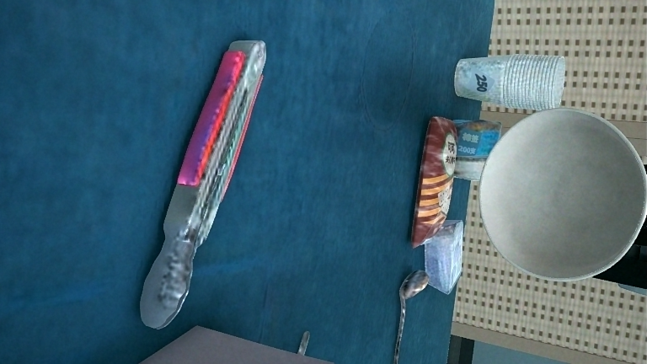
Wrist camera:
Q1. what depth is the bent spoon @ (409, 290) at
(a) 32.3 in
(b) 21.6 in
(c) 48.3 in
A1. (a) 32.3 in

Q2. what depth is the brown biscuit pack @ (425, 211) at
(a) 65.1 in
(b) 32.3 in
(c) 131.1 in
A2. (b) 32.3 in

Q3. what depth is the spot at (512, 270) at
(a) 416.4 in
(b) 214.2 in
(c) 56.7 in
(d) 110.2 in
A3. (c) 56.7 in

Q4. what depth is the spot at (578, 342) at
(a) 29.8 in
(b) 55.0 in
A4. (b) 55.0 in

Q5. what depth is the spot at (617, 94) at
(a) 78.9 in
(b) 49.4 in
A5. (b) 49.4 in

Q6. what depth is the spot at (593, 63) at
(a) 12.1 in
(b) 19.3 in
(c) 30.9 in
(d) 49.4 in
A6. (d) 49.4 in

